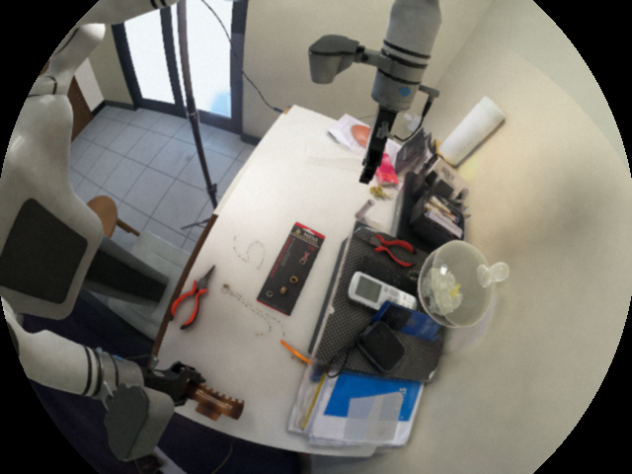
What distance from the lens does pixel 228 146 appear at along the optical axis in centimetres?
166.0

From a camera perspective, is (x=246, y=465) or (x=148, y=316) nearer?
(x=246, y=465)

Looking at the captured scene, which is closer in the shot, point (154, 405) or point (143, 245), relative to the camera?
point (154, 405)

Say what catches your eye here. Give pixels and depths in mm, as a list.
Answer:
- white remote control (368,289): 352 mm

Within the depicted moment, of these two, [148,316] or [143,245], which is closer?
[148,316]

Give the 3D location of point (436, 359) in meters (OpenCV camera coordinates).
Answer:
(0.245, 0.249, 0.355)

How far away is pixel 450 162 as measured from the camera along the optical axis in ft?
1.73

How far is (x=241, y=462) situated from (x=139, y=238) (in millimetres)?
1148

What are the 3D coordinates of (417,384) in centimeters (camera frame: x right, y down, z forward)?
(20.3, 29.5, 34.2)

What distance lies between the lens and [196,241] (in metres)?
1.32

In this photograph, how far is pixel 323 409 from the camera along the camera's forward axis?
0.997 feet

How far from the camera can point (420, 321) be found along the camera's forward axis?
35.3cm

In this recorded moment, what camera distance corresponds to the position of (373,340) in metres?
0.32

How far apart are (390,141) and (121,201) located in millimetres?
1877

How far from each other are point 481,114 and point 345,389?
26.35 inches

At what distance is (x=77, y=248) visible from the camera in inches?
7.70

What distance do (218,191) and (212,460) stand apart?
157.7 centimetres

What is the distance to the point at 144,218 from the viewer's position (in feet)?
4.17
